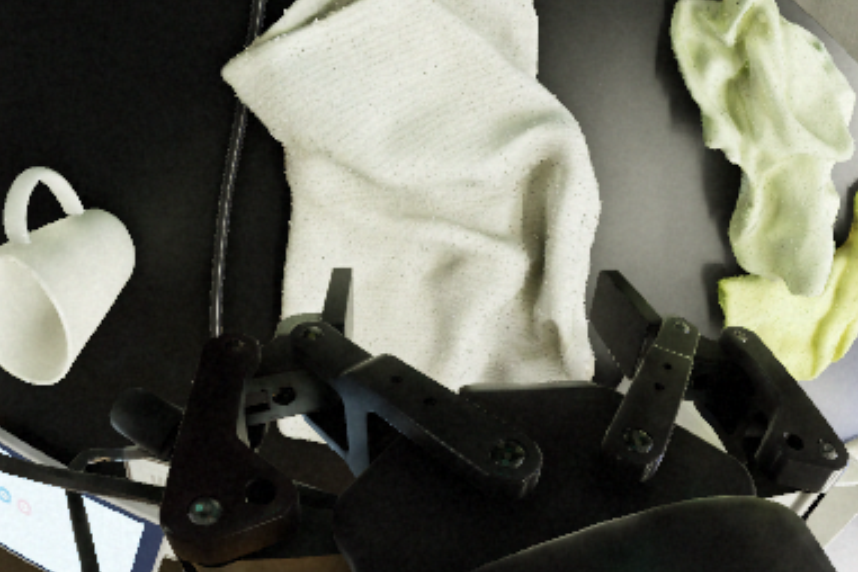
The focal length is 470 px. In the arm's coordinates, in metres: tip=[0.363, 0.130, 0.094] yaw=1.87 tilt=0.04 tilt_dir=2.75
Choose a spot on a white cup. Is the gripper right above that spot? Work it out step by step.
White cup: at (52, 314)
Spot straight below the gripper: (437, 194)
Gap right in the picture ≈ -0.255 m
Gap up in the picture ≈ -0.064 m
Picture right, in the arm's axes = (cos(yaw), sin(yaw)) = (cos(1.87), sin(1.87)) = (-0.295, 0.956)
Picture up, in the arm's axes = (-sin(yaw), cos(yaw)) = (-0.956, -0.295)
Move = gap right × picture right + gap up × picture up = -0.255 × (-0.295, 0.956) + (-0.064) × (-0.956, -0.295) = (0.136, -0.225) m
Target = tip + move = (0.363, 0.130) + (0.136, -0.225) = (0.499, -0.095) m
Length of the move = √(0.136² + (-0.225)²) = 0.263 m
Lined up (within 0.02 m)? 0.263 ≥ 0.02, so no
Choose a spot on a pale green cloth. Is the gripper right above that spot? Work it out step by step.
Pale green cloth: at (742, 84)
Spot straight below the gripper: (437, 194)
Gap right in the picture ≈ 0.210 m
Gap up in the picture ≈ 0.092 m
Picture right, in the arm's axes = (cos(yaw), sin(yaw)) = (cos(1.87), sin(1.87)) = (-0.295, 0.956)
Picture up, in the arm's axes = (-sin(yaw), cos(yaw)) = (-0.956, -0.295)
Move = gap right × picture right + gap up × picture up = 0.210 × (-0.295, 0.956) + 0.092 × (-0.956, -0.295) = (-0.150, 0.174) m
Target = tip + move = (0.363, 0.130) + (-0.150, 0.174) = (0.213, 0.304) m
Length of the move = √((-0.150)² + 0.174²) = 0.230 m
Lined up (within 0.02 m)? 0.230 ≥ 0.02, so no
